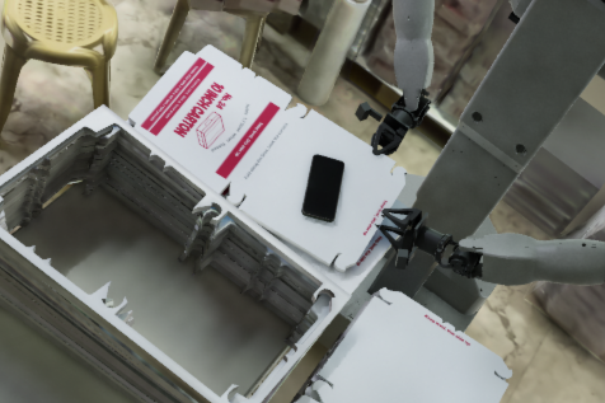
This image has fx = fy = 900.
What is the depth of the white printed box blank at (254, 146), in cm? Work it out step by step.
True size ≈ 62.2 cm
Edge pixels: (155, 84), (379, 226)
Size in pixels = √((379 - 155)² + (226 - 84)²) = 265 px
Distance from the camera = focal length × true size / size in pixels = 900 × 62.2 / 265 = 211.2 cm
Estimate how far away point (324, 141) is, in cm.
217.4
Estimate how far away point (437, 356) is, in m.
1.89
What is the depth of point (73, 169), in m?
1.92
